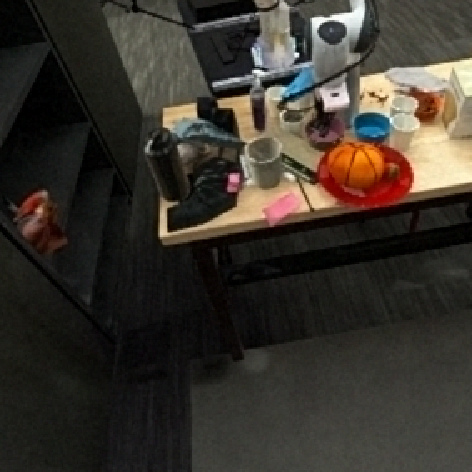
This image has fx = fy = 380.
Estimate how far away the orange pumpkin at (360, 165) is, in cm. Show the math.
Actual span ≈ 14.3 cm
Opposite edges: (327, 165), (383, 165)
Span in the image = 383 − 327 = 56 px
Distance = focal length × actual span / span in the image = 380 × 14.3 / 56 = 97.0 cm
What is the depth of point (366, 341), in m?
1.73
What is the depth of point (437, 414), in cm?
151.1
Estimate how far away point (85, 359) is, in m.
1.50
